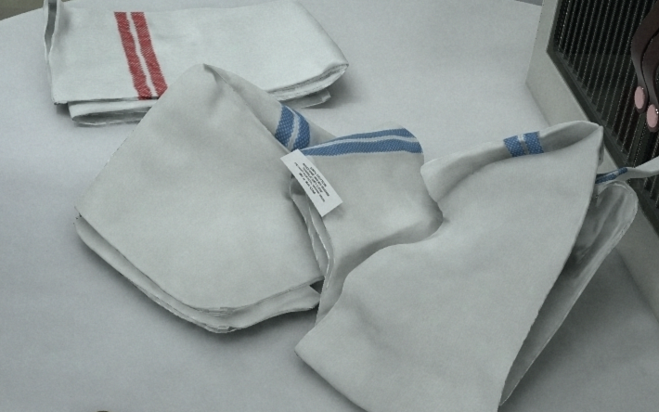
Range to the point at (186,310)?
Roughly 0.848 metres
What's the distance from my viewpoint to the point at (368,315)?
Roughly 0.832 metres
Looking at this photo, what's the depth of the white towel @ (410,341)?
Roughly 0.802 metres
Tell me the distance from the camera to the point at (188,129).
Roughly 0.903 metres
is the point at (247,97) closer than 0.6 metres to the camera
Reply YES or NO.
NO
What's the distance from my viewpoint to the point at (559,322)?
Roughly 0.814 metres
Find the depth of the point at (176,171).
Roughly 0.908 metres
